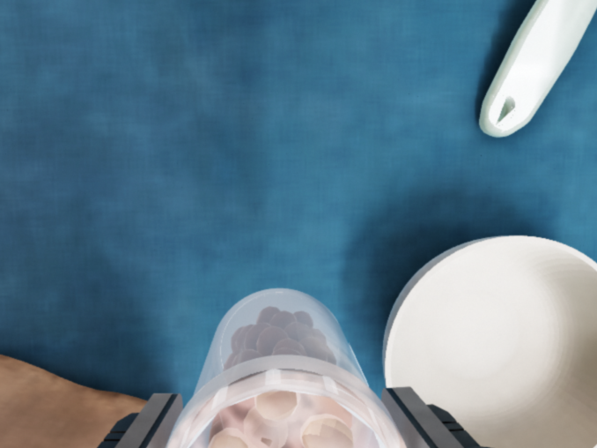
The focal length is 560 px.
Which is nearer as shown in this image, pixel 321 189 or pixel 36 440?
pixel 36 440

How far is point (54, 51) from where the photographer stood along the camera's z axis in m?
0.295

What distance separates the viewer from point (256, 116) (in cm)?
30.5

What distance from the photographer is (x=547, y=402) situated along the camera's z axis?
0.305m

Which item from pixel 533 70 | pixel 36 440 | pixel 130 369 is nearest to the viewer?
pixel 36 440

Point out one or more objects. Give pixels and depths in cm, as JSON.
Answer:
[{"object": "lint roller", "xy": [555, 11], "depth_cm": 28.3}]

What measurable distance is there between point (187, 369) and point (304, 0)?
211 mm

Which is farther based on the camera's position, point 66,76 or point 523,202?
point 523,202

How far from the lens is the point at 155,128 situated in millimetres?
302

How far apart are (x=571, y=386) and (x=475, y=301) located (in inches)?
2.52

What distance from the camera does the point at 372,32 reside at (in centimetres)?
30.4

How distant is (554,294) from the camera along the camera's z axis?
0.304 meters

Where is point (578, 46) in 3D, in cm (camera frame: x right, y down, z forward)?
(15.3, -9.7, 31.2)

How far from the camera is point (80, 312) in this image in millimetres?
309

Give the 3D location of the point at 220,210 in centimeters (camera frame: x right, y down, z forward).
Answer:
(-4.3, -0.7, 30.8)

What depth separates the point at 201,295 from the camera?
312 millimetres

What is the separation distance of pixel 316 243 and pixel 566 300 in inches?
5.30

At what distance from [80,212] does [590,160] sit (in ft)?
0.928
